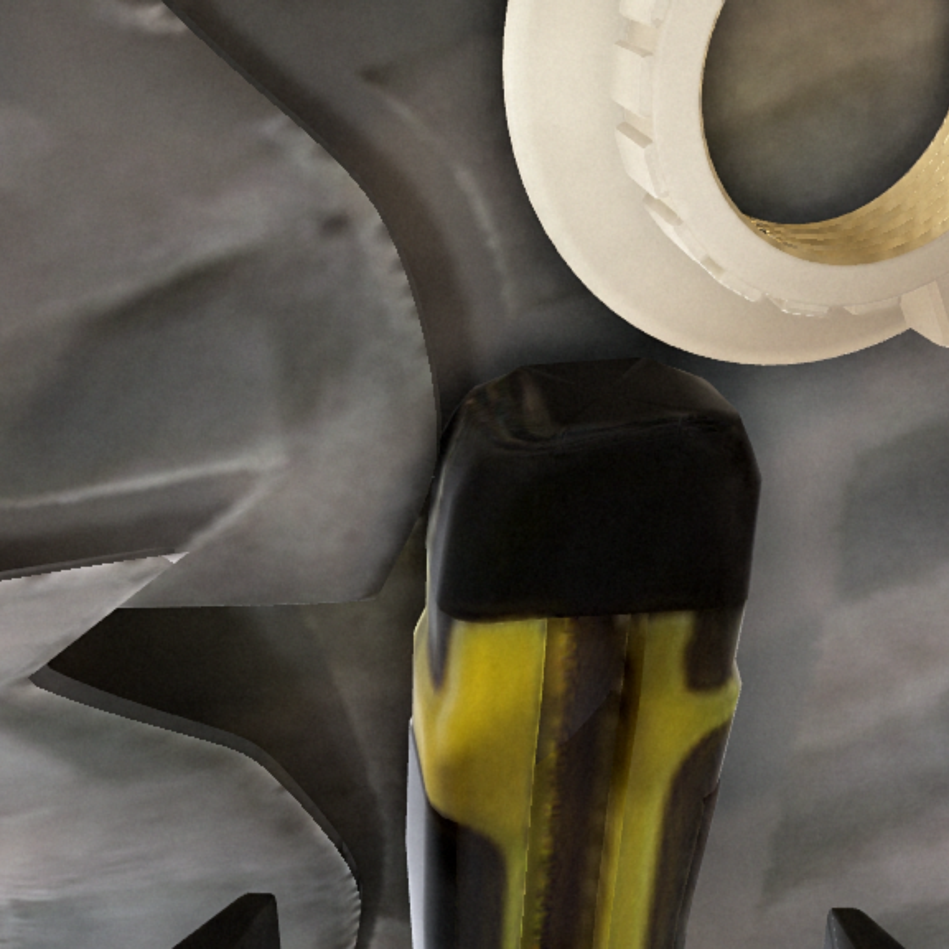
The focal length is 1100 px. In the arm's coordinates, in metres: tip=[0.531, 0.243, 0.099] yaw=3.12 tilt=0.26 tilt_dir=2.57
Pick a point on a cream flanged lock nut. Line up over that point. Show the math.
Cream flanged lock nut: at (603, 178)
Going straight down, the gripper lands at: (526, 847)
Offset right in the image ≈ 0.010 m
Offset up in the image ≈ 0.069 m
Image right, in the arm's axes = (cos(yaw), sin(yaw)) = (cos(3.12), sin(3.12)) = (-1.000, 0.022)
Image up, in the arm's axes = (-sin(yaw), cos(yaw)) = (-0.022, -1.000)
Move = offset right × image right + offset up × image up = 0.010 × (-1.000, 0.022) + 0.069 × (-0.022, -1.000) = (-0.012, -0.069) m
New position = tip + move = (0.531, 0.243) + (-0.012, -0.069) = (0.519, 0.174) m
Length of the move = √((-0.012)² + (-0.069)²) = 0.070 m
Lined up to begin with (within 0.02 m)? 0.070 ≥ 0.02, so no
